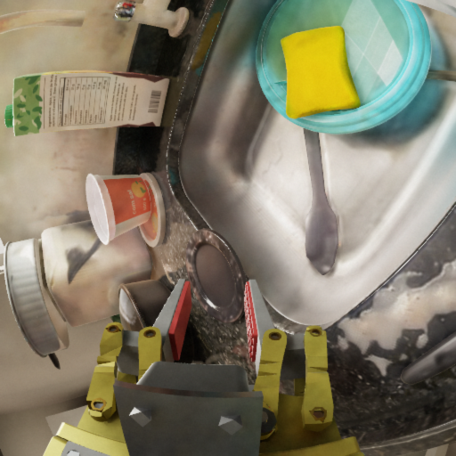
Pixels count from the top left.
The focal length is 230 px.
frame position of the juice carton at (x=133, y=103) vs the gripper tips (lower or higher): higher
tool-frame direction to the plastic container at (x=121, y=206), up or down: up
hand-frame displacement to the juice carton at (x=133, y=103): left 11.8 cm / up 17.7 cm / forward 15.2 cm
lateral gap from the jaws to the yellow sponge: right 10.4 cm
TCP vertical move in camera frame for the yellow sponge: up
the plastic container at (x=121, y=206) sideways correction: left 15.4 cm
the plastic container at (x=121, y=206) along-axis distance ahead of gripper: 18.0 cm
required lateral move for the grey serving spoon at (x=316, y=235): right
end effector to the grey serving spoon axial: 12.4 cm
